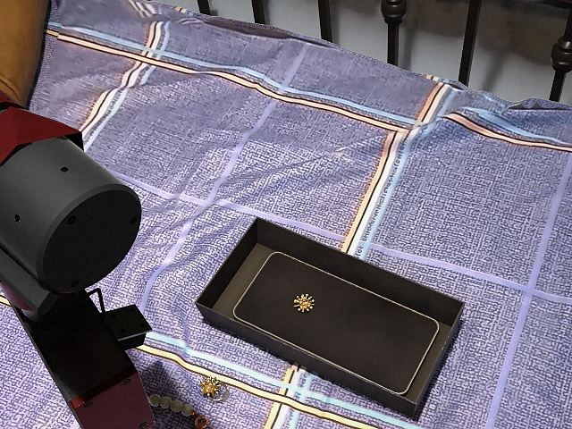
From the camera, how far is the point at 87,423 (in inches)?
20.10

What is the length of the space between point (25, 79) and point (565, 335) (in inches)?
23.11

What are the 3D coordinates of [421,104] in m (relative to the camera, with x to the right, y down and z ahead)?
(0.139, -0.113, 0.871)

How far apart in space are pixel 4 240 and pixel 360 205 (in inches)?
18.31

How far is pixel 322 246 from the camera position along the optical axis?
0.74 meters

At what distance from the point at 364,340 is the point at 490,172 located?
0.22 metres

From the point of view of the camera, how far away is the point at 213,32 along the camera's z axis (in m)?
0.94

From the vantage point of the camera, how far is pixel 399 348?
0.70 meters

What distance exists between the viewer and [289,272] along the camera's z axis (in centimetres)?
75.0

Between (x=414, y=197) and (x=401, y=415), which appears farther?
(x=414, y=197)

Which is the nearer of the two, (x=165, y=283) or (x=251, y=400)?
(x=251, y=400)

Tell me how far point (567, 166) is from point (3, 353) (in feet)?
1.76

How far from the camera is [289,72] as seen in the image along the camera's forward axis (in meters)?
0.91

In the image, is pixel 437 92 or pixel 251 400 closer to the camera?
pixel 251 400

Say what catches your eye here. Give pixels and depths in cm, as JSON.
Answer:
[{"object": "gold cluster earring", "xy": [207, 385], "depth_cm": 69.3}, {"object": "beaded bracelet", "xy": [178, 406], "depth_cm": 68.2}]

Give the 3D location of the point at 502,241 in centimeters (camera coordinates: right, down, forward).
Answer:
(19.6, 2.5, 76.6)

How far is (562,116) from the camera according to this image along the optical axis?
2.718ft

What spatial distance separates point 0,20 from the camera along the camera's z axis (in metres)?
0.89
